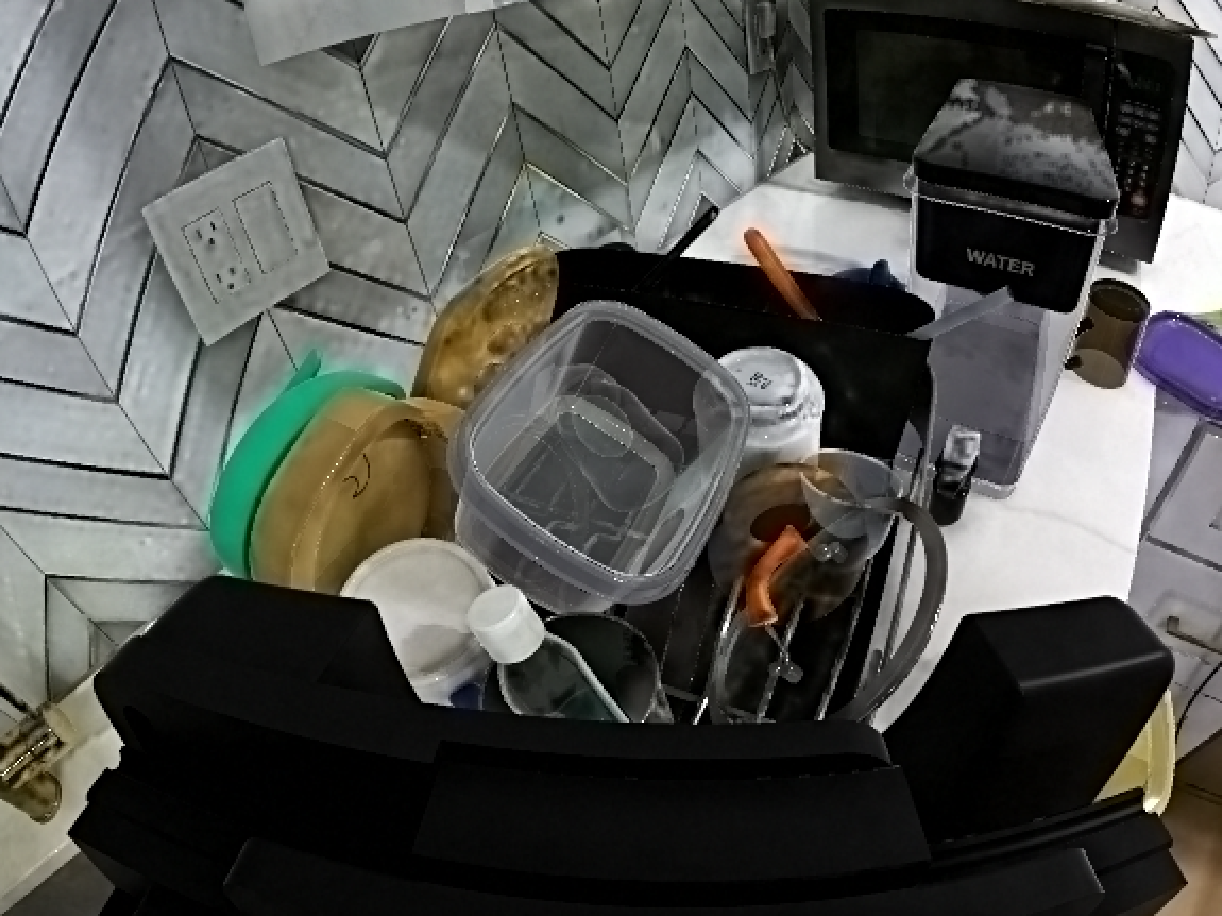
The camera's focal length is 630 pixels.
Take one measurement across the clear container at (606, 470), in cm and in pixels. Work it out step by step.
True size ≈ 10.9 cm
Edges: (484, 387), (709, 537)
Size in the image = sqrt((709 - 484)^2 + (537 - 387)^2) = 270 px
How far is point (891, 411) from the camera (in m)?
0.390
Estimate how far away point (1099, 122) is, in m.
0.578
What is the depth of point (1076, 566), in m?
0.370
